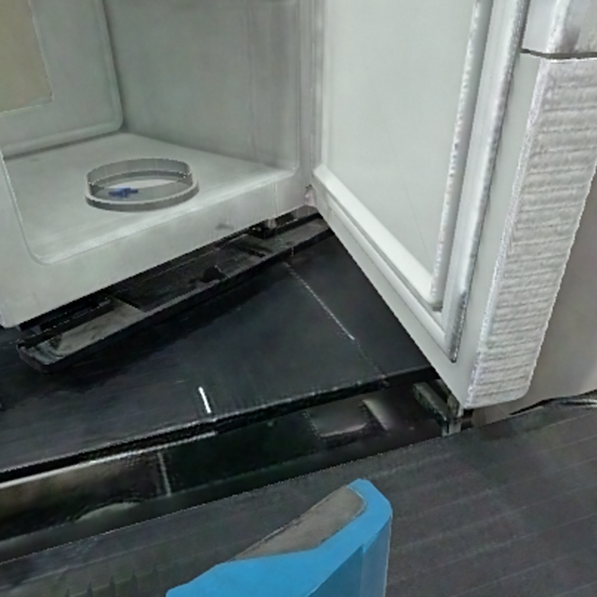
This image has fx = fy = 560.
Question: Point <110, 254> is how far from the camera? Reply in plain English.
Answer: The scene depth at point <110, 254> is 0.419 m.

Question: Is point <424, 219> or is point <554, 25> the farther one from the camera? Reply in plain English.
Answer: Of point <424, 219> and point <554, 25>, the one with the larger depth is point <424, 219>.

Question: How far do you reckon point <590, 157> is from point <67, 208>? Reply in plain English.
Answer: The segment joining point <590, 157> and point <67, 208> has a length of 0.380 m.

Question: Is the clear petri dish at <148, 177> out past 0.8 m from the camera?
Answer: no

